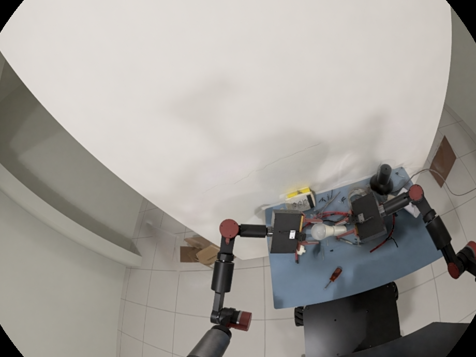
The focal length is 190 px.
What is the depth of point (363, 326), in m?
0.633
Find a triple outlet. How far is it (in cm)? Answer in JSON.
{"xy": [299, 201], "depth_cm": 73.8}
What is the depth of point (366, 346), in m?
0.552
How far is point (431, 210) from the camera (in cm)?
34.3
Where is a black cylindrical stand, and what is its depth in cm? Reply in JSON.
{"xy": [383, 178], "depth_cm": 58.5}
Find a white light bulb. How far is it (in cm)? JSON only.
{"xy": [325, 231], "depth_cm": 56.1}
